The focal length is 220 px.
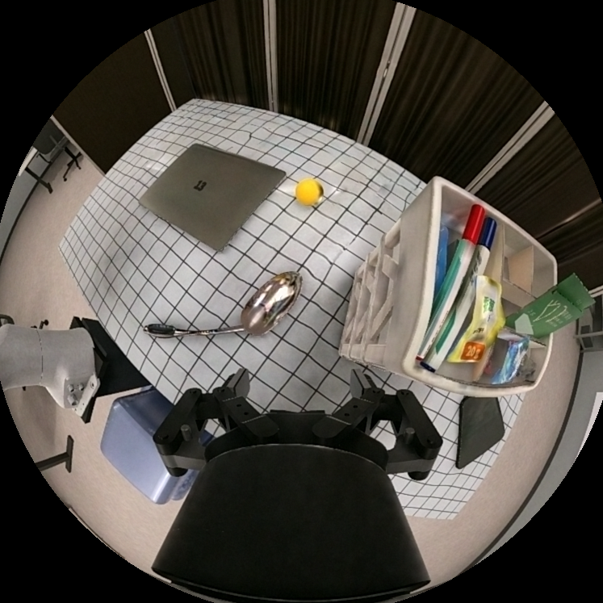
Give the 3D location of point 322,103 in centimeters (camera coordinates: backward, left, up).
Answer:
(-58.3, -7.7, 75.9)

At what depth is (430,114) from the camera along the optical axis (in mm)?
409

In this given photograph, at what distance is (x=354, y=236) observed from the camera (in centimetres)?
37.9

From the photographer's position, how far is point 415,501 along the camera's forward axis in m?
0.277

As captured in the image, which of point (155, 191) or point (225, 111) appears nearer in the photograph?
point (155, 191)

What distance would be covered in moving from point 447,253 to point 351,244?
0.234 m

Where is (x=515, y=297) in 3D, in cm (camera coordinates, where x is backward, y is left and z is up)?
(-14.6, -22.1, 0.4)

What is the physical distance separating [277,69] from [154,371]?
1063 mm

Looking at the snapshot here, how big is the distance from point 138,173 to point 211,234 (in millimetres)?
383

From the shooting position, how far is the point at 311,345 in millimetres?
341

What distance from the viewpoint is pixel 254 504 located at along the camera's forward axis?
3.1 cm

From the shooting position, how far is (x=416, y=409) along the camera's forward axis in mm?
99

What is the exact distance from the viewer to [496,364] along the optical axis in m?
0.145

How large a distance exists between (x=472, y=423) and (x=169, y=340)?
624mm

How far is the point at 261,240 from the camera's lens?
372mm

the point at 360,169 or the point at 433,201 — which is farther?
the point at 360,169

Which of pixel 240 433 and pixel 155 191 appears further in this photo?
pixel 155 191
